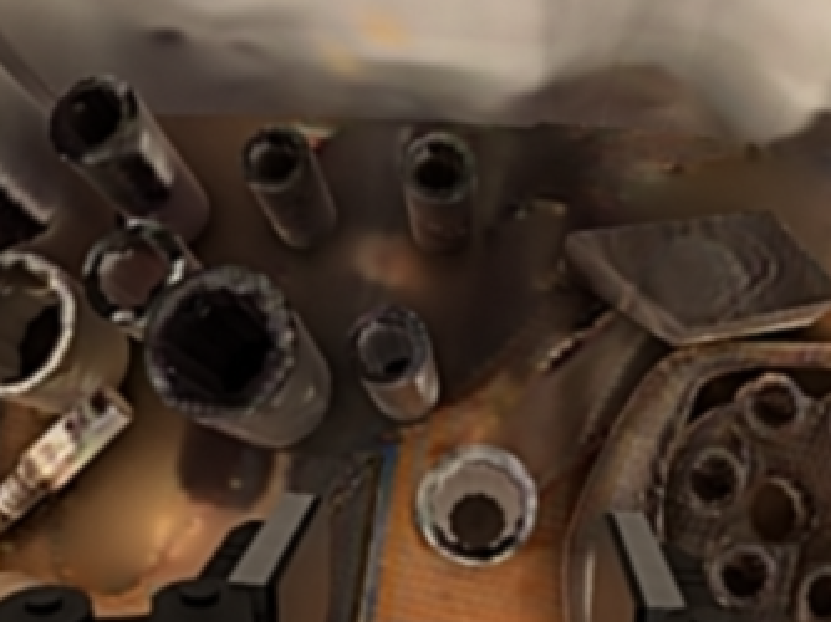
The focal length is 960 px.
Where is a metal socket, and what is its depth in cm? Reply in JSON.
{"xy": [481, 493], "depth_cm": 21.8}
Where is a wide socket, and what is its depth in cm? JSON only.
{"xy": [3, 327], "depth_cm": 22.2}
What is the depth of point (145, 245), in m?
0.212
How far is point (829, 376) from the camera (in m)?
0.244
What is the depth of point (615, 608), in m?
0.131
